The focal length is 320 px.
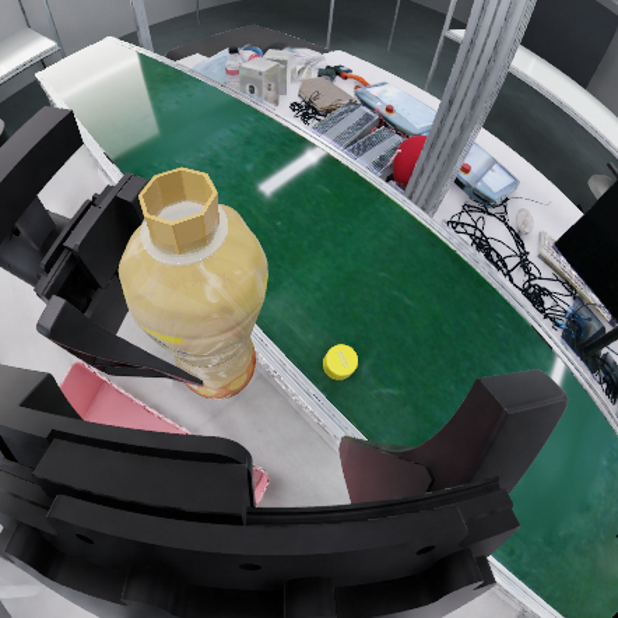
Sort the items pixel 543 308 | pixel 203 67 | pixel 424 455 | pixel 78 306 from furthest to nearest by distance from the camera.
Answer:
pixel 203 67 > pixel 543 308 > pixel 78 306 > pixel 424 455

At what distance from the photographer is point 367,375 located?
320 millimetres

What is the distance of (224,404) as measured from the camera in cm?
48.3

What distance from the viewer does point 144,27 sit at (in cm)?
78.3

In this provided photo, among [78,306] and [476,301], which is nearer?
[78,306]

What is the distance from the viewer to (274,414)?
1.595 feet

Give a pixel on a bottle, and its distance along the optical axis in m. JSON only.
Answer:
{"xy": [203, 245], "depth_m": 0.104}

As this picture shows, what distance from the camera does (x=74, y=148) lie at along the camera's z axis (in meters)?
0.13

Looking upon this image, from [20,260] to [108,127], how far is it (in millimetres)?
455

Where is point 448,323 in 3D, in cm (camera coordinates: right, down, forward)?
(16.1, 1.8, 35.2)

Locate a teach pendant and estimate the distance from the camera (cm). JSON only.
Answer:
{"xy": [415, 113], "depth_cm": 84.2}

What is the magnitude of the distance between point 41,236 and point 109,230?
50 mm

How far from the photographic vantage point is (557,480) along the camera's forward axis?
0.28 m

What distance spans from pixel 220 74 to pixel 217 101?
647mm

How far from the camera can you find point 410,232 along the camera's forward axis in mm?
399

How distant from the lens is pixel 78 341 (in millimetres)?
139

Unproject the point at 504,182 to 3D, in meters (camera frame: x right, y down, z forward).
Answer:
(0.615, -0.375, 0.831)

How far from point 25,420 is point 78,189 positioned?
33.68 inches

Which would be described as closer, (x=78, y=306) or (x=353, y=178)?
(x=78, y=306)
